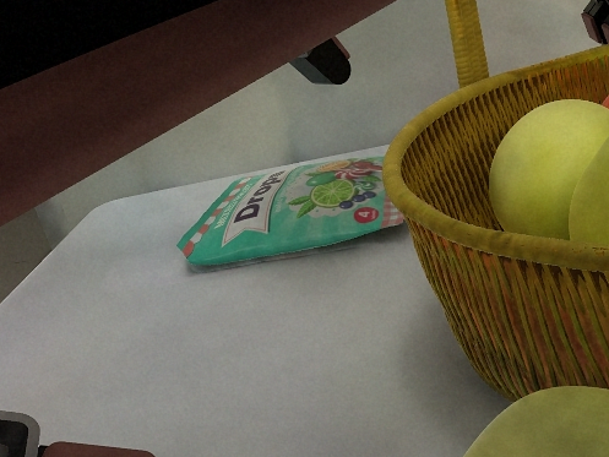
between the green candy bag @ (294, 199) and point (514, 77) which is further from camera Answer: My answer is the green candy bag @ (294, 199).
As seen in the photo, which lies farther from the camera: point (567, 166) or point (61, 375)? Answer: Point (61, 375).
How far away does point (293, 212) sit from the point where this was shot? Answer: Looks like 469 mm.
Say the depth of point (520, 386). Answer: About 262 mm from the camera.
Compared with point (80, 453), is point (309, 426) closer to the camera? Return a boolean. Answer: False
